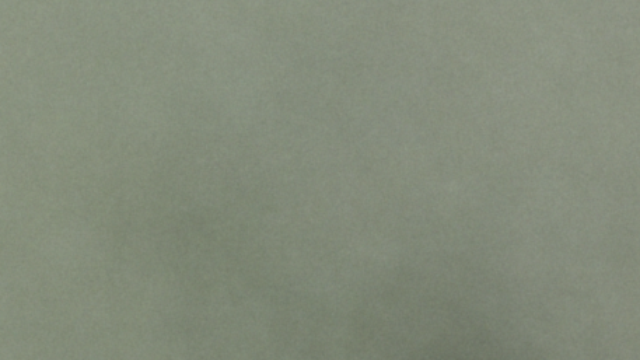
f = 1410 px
the spot at x=158, y=98 distance from viewpoint ... 0.251 meters.
the spot at x=553, y=342 / the spot at x=444, y=88 distance ... 0.047 meters.
the spot at x=245, y=7 ↔ the spot at x=74, y=27 distance ... 0.031 meters.
